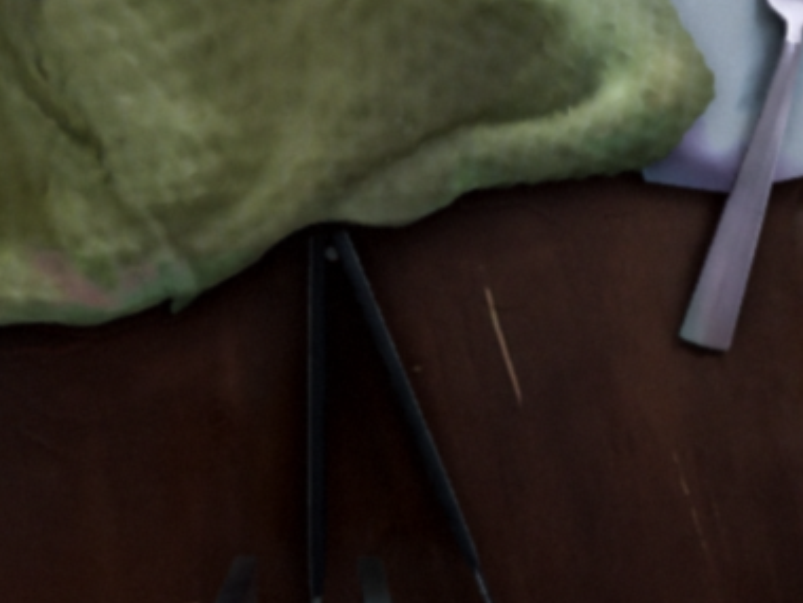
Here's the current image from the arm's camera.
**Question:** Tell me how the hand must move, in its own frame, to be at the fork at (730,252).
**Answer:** right: 155 mm, up: 99 mm, forward: 58 mm

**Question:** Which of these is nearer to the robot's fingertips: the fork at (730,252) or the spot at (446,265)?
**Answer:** the spot at (446,265)

